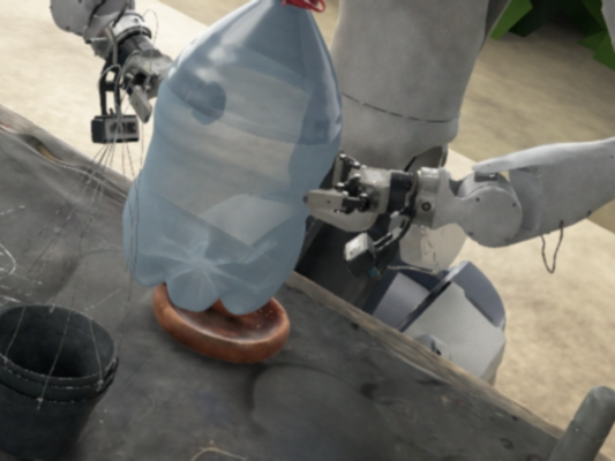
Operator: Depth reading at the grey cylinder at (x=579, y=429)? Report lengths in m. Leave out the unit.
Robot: 1.46
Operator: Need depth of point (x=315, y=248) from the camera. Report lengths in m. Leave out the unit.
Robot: 2.27
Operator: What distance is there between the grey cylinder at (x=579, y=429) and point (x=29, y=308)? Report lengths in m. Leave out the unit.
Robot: 0.65
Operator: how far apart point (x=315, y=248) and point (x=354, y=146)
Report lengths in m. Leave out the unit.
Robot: 0.47
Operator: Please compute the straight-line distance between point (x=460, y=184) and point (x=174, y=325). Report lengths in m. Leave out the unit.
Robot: 0.42
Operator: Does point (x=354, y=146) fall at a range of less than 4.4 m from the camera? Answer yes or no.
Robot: Yes.
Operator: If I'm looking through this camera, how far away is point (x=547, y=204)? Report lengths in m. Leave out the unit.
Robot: 1.60
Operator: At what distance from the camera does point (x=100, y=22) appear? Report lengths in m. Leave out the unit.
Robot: 1.68
